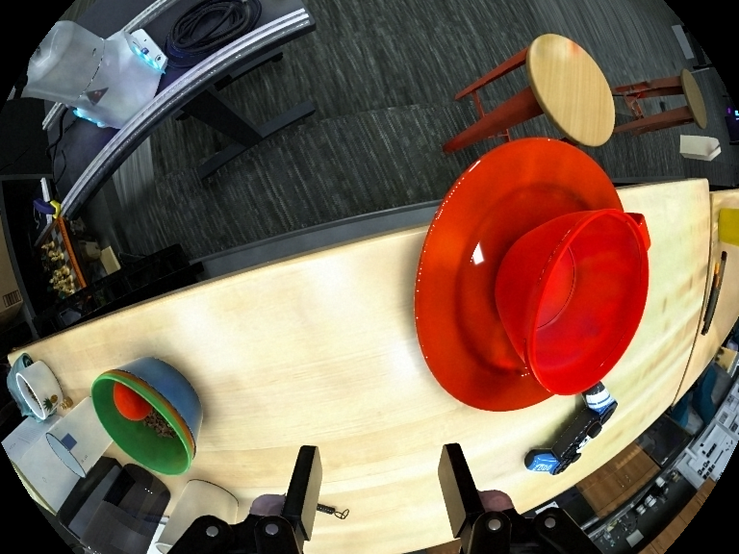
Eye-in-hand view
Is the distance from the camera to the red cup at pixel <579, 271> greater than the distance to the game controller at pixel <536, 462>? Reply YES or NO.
NO

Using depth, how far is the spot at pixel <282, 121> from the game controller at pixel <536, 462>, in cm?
125.3 centimetres

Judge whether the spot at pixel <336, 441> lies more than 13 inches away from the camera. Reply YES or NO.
NO

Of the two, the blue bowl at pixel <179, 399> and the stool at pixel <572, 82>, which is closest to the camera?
the blue bowl

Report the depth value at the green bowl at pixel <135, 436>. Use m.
0.188 metres

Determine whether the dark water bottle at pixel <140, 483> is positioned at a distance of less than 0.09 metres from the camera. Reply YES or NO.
NO

